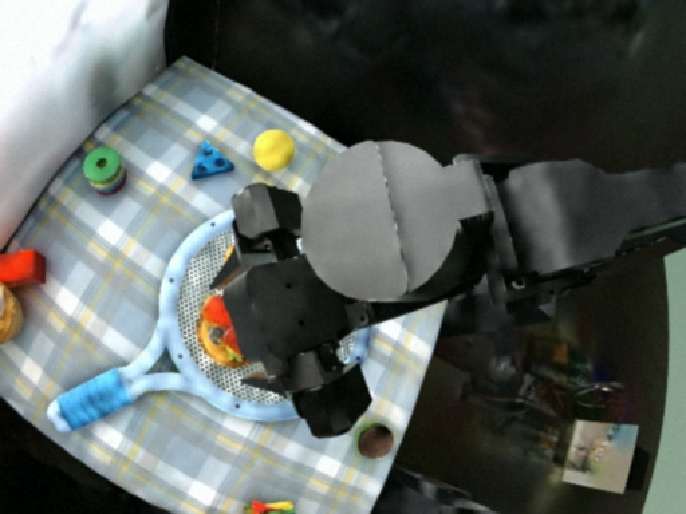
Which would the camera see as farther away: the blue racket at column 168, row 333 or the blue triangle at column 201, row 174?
blue triangle
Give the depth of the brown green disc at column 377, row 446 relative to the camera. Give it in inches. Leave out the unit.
12.7
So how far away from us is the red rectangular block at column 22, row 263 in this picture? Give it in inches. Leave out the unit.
8.5
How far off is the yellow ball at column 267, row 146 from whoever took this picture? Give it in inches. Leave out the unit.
13.4
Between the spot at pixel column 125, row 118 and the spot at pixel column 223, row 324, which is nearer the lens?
spot at pixel column 223, row 324
